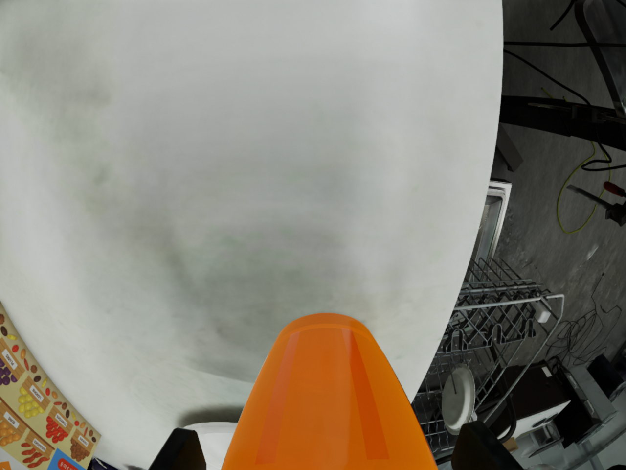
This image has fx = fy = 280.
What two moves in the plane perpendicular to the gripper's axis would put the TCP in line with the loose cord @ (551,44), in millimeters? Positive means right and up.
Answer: [274, 288]
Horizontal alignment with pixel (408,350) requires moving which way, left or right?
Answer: right
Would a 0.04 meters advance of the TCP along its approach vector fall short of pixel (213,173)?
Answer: nope
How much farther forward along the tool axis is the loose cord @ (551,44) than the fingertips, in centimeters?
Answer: 12.3
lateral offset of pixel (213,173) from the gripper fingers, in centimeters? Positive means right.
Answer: -4.3
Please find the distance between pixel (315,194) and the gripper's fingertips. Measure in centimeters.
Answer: 8.7
